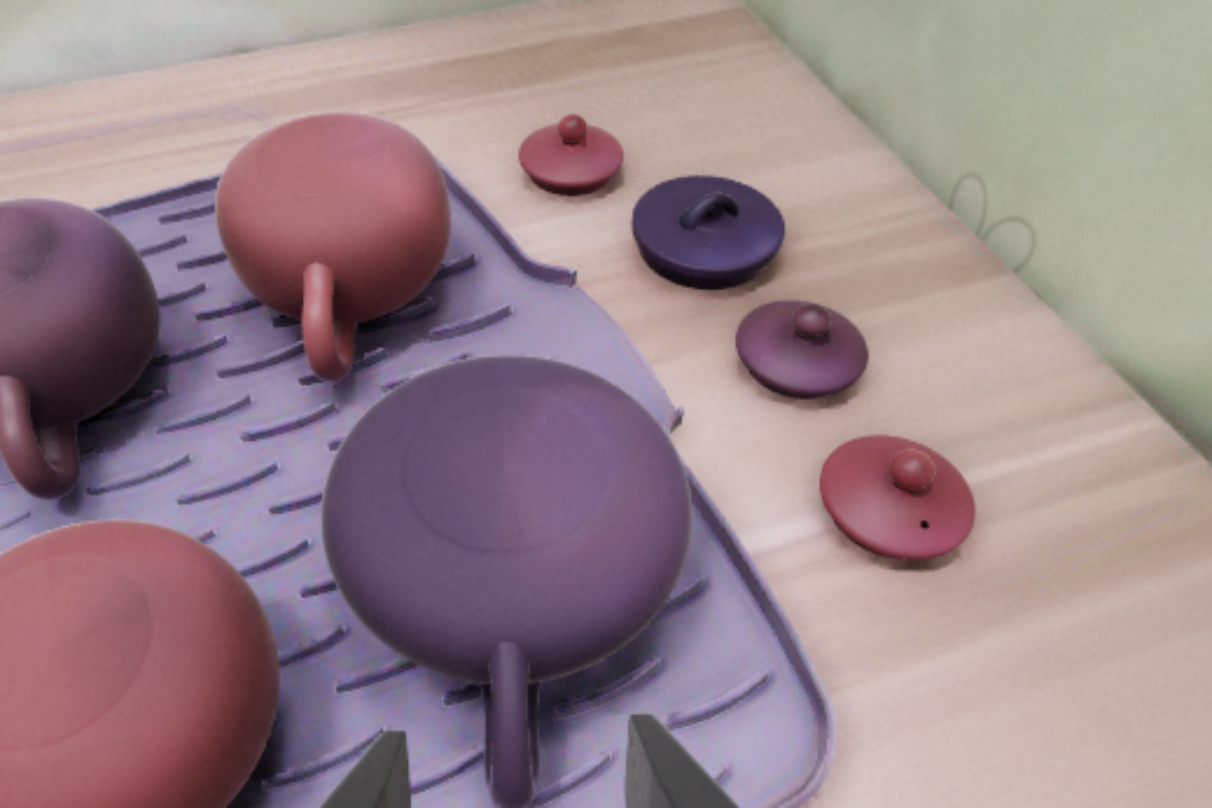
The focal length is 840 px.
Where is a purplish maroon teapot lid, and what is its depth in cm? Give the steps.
Position in the image: (797, 360)
Opposite edges: (735, 349), (868, 349)
Size in the image = 868 − 735 = 133 px
Physical size ≈ 4.6 cm
Depth = focal length × physical size ÷ size in the image = 840 × 4.6 ÷ 133 = 29.1 cm
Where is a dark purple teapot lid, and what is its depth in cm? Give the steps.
Position in the image: (701, 248)
Opposite edges: (632, 232), (784, 232)
Size in the image = 784 − 632 = 152 px
Physical size ≈ 5.8 cm
Depth = focal length × physical size ÷ size in the image = 840 × 5.8 ÷ 152 = 32.1 cm
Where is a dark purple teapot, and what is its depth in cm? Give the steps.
Position in the image: (514, 491)
Opposite edges: (338, 448), (628, 642)
Size in the image = √((628 − 338)² + (642 − 448)²) = 349 px
Physical size ≈ 8.7 cm
Depth = focal length × physical size ÷ size in the image = 840 × 8.7 ÷ 349 = 20.9 cm
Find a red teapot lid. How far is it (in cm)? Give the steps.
Position in the image: (872, 493)
Opposite edges: (822, 497), (973, 497)
Size in the image = 973 − 822 = 151 px
Physical size ≈ 4.5 cm
Depth = focal length × physical size ÷ size in the image = 840 × 4.5 ÷ 151 = 25.0 cm
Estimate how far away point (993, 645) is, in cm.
23.6
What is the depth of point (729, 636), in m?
0.238
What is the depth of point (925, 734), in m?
0.222
